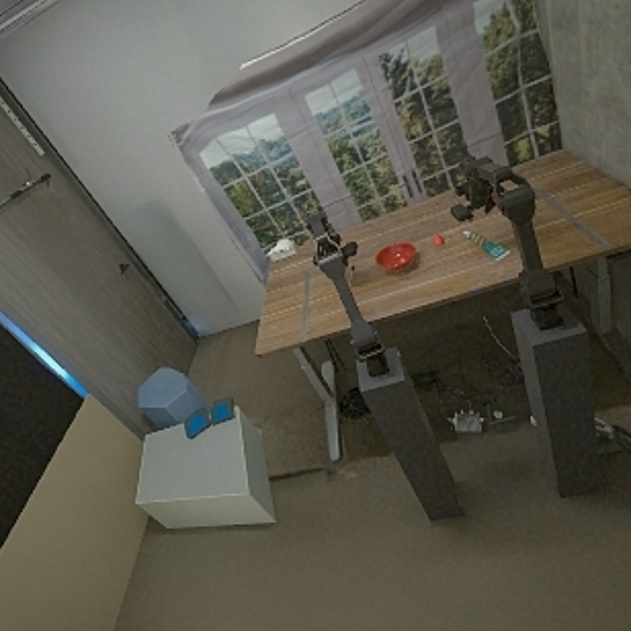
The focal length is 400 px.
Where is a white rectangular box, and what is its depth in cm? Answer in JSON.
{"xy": [228, 482], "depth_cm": 186.9}
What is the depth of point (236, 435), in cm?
207.3
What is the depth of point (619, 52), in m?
1.255
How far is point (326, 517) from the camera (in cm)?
183.5
